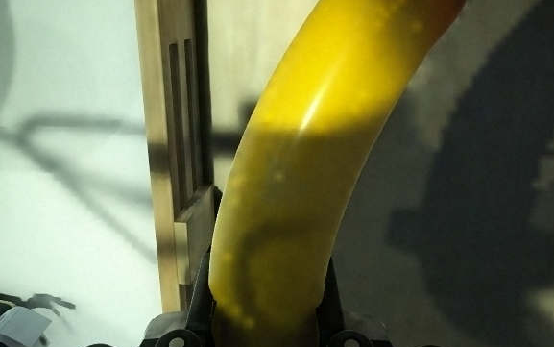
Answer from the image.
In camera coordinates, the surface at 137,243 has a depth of 27 centimetres.
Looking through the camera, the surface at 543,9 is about 20 centimetres away.
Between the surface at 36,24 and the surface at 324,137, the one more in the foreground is the surface at 324,137.
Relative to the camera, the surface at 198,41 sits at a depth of 22 centimetres.
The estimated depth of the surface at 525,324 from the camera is 25 centimetres.
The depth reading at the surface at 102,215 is 26 centimetres.
